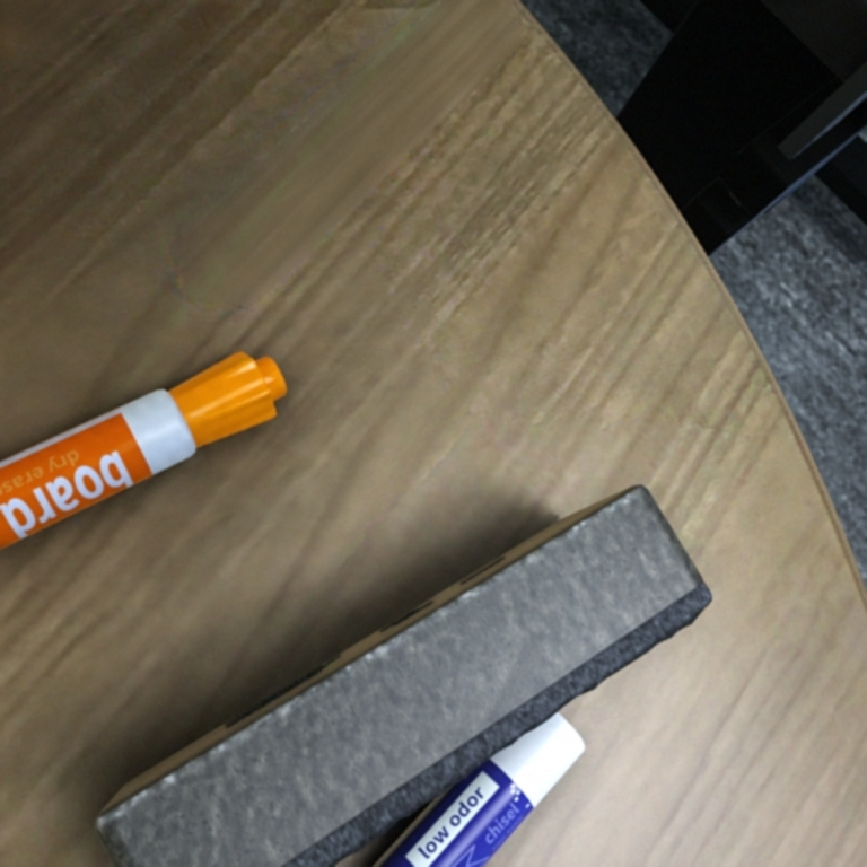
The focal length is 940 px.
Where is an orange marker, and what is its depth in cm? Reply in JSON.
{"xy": [147, 445], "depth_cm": 21.1}
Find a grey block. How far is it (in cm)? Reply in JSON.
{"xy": [515, 640], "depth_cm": 18.3}
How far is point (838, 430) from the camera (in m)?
1.117
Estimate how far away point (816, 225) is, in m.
1.186
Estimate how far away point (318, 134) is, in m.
0.258
